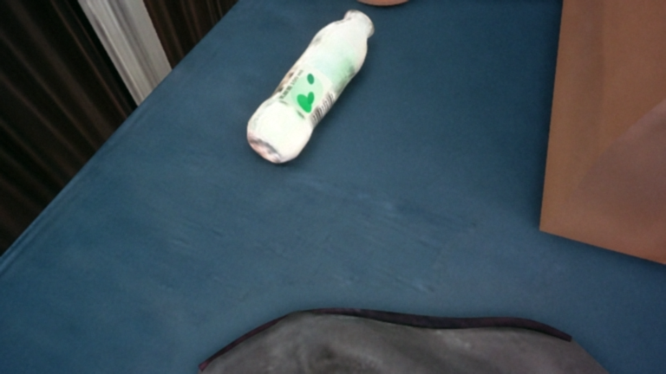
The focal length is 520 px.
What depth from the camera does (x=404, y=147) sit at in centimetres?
34.2

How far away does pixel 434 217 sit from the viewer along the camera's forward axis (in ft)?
1.056

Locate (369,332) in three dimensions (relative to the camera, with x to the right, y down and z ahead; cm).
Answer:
(1.9, 7.6, 27.1)

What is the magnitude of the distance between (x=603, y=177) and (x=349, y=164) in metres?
0.148

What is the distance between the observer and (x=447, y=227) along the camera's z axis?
12.57 inches

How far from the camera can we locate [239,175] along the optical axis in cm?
33.2

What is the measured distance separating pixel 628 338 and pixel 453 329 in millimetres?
99

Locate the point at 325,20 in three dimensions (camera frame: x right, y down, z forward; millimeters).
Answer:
(-5, -123, 386)

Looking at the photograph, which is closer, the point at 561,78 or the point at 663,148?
the point at 663,148

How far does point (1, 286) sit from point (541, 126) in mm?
348

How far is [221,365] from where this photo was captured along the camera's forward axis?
274 millimetres

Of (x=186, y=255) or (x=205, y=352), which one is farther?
(x=186, y=255)

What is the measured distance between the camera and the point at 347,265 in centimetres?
30.9

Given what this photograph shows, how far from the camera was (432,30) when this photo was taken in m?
0.383

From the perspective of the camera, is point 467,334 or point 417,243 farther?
point 417,243

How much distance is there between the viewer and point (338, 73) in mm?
330

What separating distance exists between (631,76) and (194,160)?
246 millimetres

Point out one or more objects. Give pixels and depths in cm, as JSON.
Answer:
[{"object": "white bottle", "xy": [338, 51], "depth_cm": 33.1}]
